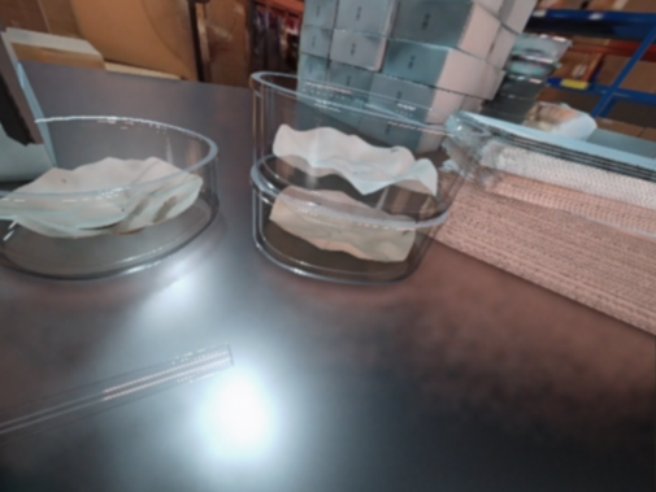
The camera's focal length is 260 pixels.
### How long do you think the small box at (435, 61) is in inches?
8.5 inches

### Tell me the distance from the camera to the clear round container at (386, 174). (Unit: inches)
5.9 inches

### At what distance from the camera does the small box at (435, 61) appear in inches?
20.8 inches

